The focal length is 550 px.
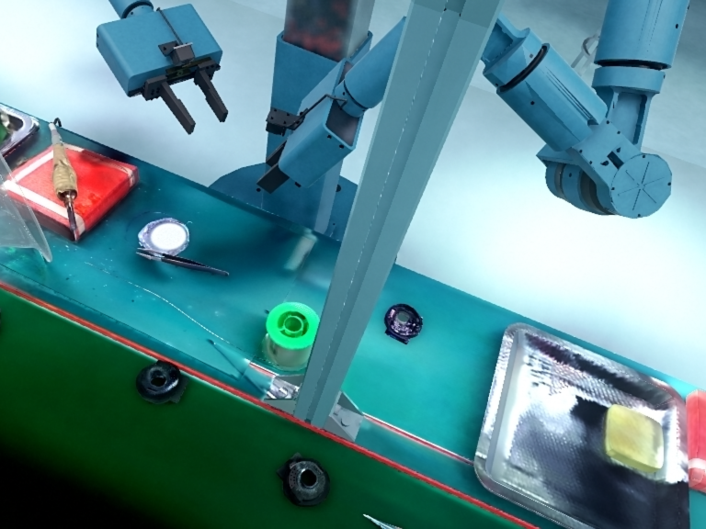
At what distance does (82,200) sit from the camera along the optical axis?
28.81 inches

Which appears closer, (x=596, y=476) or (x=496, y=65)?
(x=496, y=65)

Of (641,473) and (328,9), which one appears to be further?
(328,9)

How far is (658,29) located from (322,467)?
1.986 ft

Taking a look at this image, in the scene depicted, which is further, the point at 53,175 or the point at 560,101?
the point at 53,175

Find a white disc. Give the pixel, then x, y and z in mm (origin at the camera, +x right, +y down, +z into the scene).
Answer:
[169,242], at (-257, -30, 755)

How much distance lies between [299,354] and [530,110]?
37.2 centimetres

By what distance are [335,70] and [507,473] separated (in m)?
0.51

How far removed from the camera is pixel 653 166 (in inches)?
24.91

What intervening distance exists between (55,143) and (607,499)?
0.85 metres

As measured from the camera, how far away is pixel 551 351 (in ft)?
2.49

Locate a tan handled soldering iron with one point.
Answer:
(66, 187)

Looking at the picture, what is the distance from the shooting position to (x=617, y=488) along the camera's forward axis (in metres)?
0.67

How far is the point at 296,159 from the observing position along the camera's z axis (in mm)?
610

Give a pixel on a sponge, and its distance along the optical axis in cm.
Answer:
(635, 438), 69.1 cm

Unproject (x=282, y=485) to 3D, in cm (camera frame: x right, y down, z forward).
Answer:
(-7.7, 23.9, 59.2)

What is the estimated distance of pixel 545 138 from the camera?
614 mm

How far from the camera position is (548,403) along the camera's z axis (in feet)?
2.36

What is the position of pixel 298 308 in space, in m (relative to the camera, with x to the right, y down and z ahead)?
(-0.067, 0.053, 0.667)

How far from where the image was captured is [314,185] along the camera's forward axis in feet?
3.88
